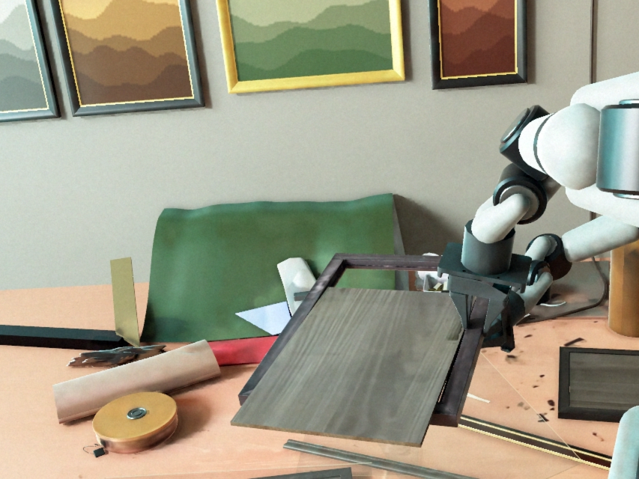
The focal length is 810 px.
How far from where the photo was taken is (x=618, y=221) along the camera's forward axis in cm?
130.5

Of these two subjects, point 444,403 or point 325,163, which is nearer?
point 444,403

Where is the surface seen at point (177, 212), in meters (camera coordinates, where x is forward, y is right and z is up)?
(2.235, -0.391, 0.075)

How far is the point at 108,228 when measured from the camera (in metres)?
2.311

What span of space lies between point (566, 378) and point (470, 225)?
82.3 centimetres

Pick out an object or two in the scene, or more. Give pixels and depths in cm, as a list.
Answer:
- gold round disc (127, 421): 159.6 cm
- wood grain backing board (398, 349): 97.0 cm
- dark grey thin strip (353, 457): 146.6 cm
- long black bar (34, 337): 202.5 cm
- beige cardboard roll (200, 368): 177.6 cm

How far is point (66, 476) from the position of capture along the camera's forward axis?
4.976 feet

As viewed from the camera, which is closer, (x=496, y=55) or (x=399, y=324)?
(x=399, y=324)

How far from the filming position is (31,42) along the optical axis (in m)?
2.130

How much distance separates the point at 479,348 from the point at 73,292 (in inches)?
64.92

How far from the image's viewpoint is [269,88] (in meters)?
2.104

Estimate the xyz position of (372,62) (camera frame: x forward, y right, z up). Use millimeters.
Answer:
(2069, 136, 453)

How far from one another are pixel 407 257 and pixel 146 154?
1.224 m

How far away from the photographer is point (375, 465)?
1.441 metres

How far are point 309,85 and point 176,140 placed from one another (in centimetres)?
39.8

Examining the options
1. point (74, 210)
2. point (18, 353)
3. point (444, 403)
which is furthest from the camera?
point (74, 210)

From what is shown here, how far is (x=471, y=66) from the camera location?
80.69 inches

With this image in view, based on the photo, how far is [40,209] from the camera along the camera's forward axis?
2.308 m
